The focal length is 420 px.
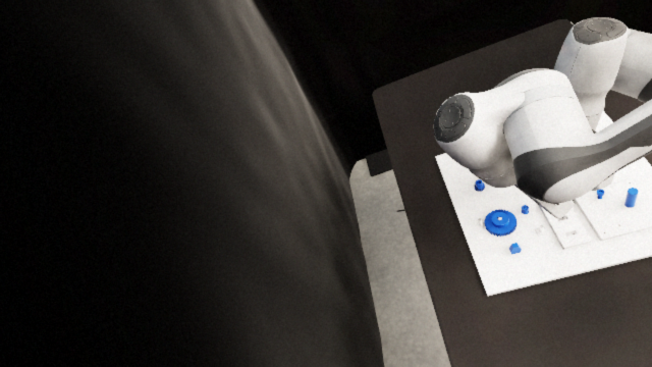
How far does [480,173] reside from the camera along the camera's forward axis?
25.25 inches

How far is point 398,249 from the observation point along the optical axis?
1.928 m

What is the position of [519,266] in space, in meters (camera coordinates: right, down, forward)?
(0.371, 0.159, 0.806)

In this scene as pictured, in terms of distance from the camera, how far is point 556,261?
2.579 ft

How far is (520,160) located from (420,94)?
0.751m

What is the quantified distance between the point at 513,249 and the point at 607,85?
0.331 m

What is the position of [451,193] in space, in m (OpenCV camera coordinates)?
(0.290, 0.022, 0.969)

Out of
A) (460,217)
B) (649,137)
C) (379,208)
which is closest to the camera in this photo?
(649,137)

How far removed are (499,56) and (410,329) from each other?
107.1cm

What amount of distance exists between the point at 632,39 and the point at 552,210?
0.300 m

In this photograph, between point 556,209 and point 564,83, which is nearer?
point 564,83

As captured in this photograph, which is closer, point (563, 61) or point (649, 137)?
point (649, 137)

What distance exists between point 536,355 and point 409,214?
38.5 centimetres

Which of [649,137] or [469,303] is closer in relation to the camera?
[649,137]

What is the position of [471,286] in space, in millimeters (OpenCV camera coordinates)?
(284, 202, 822)

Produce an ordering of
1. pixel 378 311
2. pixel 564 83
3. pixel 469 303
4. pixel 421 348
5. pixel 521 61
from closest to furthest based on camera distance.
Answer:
1. pixel 564 83
2. pixel 469 303
3. pixel 521 61
4. pixel 421 348
5. pixel 378 311

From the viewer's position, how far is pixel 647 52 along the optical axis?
637 mm

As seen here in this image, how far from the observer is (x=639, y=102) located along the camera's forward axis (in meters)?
0.945

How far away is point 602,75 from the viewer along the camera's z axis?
629 mm

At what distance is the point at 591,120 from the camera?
68.1cm

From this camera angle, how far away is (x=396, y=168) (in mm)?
1087

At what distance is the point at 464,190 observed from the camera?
962 millimetres

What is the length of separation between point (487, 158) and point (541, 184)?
0.322 feet
